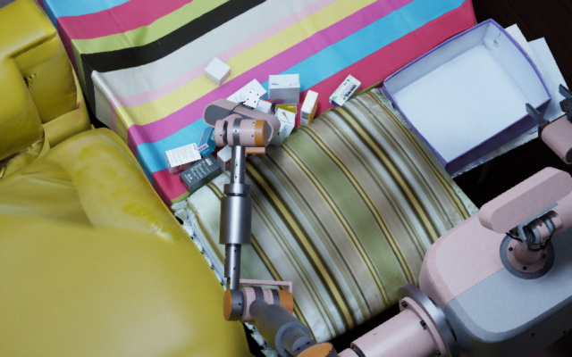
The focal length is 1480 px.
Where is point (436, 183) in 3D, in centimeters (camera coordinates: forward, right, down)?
(308.1, 31.4, 1.0)

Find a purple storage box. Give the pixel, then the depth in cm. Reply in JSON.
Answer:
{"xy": [467, 102], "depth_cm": 334.4}

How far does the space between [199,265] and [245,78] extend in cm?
45.3

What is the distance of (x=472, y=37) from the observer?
3337 mm

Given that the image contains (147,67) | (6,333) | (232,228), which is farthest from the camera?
(147,67)

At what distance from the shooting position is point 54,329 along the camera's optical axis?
2972mm

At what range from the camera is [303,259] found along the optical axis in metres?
2.997

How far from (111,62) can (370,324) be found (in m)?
0.943

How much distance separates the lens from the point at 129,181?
3.118 meters

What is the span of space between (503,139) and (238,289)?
81.3cm

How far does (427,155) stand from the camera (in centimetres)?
311.8

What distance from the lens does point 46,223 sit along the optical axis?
3.061 meters

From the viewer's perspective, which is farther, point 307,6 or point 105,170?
point 307,6

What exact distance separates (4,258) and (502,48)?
1.202 meters

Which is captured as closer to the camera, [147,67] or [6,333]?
[6,333]

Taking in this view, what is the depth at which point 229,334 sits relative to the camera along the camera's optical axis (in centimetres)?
299.4

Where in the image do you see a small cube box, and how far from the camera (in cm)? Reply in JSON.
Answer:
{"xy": [221, 72], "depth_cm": 321.2}

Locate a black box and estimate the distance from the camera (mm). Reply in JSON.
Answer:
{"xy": [198, 177], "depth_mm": 3109}

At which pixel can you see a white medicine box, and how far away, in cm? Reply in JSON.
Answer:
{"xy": [183, 159], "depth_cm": 311.9}

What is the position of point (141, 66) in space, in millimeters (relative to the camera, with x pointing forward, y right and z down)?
(3222, -315, -245)

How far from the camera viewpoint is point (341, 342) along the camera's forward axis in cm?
356.5
